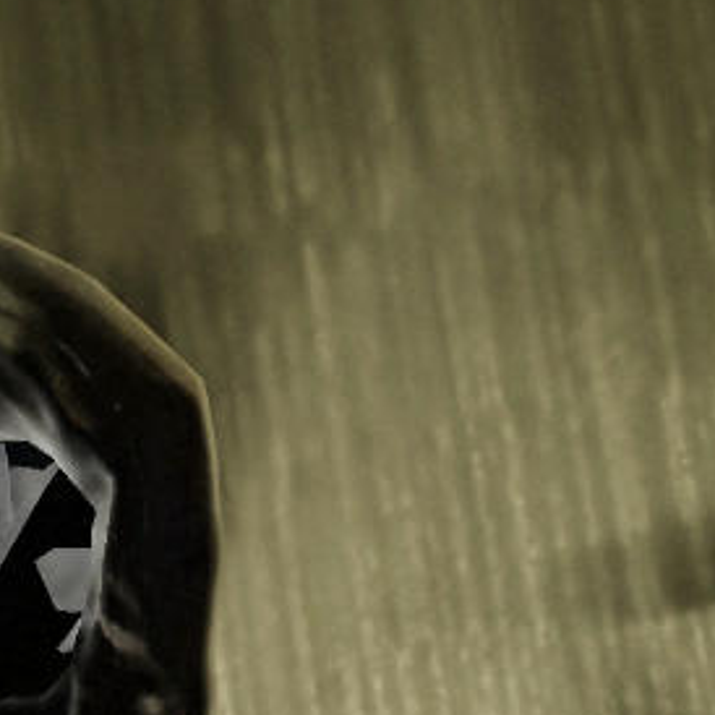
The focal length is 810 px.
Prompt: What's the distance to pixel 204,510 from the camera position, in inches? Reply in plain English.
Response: The depth of pixel 204,510 is 11.8 in.

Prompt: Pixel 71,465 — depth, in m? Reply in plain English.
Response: The distance from the camera to pixel 71,465 is 0.304 m.

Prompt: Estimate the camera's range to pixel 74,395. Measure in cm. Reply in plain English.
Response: The camera sees pixel 74,395 at a depth of 27.6 cm.

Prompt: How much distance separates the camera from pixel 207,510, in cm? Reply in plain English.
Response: In this image, the depth of pixel 207,510 is roughly 30.2 cm.

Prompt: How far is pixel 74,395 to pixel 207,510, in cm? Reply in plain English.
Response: As the crow flies, pixel 74,395 to pixel 207,510 is 6.6 cm.

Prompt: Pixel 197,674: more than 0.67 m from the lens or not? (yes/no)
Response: no

